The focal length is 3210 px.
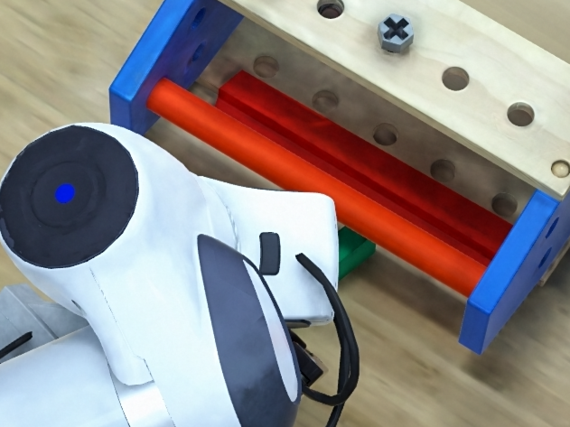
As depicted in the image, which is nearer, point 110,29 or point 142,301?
point 142,301

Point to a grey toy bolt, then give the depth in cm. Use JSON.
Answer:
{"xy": [389, 30], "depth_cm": 173.7}

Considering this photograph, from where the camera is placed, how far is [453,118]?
172.1 centimetres

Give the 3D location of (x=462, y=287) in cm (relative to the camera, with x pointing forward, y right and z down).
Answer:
(173.9, 9.6, 4.0)

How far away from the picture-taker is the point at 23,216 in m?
1.447

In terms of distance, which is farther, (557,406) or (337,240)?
(557,406)

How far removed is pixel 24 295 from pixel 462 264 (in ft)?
0.830

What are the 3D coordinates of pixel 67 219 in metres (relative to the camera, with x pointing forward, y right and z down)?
(1.439, -0.098, 0.003)

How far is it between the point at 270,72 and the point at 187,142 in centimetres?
6.6

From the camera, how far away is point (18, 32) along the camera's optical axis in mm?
1872

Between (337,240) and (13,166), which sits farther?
(337,240)

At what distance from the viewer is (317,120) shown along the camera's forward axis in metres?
1.842

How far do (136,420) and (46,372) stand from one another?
0.052 metres

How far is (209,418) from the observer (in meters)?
1.445

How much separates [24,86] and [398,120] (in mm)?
217

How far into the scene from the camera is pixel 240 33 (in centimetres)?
186.5

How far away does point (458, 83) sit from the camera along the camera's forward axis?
181.0cm

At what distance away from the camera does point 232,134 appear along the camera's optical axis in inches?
69.68
